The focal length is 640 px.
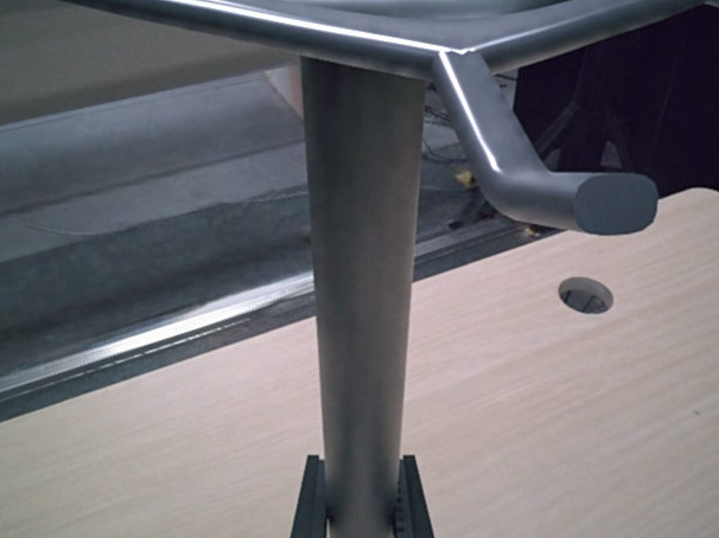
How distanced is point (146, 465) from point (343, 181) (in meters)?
0.434

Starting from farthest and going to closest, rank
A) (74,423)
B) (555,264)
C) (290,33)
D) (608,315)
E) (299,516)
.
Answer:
(555,264), (608,315), (74,423), (299,516), (290,33)

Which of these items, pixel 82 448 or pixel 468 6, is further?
pixel 82 448

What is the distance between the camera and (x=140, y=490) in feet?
1.495

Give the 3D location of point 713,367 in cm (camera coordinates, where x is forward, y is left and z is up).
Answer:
(54.1, -30.0, -8.4)

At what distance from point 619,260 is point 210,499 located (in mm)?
450

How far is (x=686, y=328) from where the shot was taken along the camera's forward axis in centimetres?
57.4

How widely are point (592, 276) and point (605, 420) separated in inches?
6.71

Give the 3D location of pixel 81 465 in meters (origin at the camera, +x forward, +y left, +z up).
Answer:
(0.470, 0.206, -0.146)

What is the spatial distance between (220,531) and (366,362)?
36.3 centimetres

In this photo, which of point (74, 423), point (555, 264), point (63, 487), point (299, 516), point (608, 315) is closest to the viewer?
point (299, 516)

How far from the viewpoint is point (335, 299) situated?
0.114 m

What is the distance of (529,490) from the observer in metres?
0.457

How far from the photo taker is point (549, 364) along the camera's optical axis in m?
0.543

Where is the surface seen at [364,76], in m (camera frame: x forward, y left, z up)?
(0.086, -0.001, 0.026)

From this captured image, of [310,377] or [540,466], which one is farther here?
[310,377]

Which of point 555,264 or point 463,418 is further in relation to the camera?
point 555,264

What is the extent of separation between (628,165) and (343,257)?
67.10 inches

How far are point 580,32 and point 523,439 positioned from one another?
467 millimetres

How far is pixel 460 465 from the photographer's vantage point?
0.471 m

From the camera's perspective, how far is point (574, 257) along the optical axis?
2.121 ft

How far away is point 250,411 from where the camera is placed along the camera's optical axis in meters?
0.506

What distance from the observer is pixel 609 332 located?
0.571m
